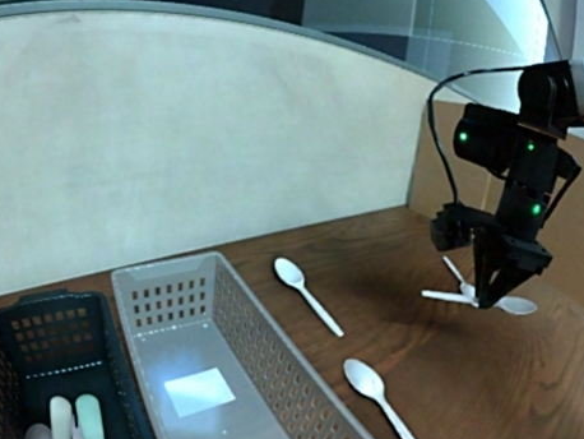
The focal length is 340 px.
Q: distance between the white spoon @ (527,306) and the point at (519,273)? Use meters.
0.083 m

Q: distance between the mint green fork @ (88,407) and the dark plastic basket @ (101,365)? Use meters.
0.072 m

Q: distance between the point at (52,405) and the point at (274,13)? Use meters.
0.621 m

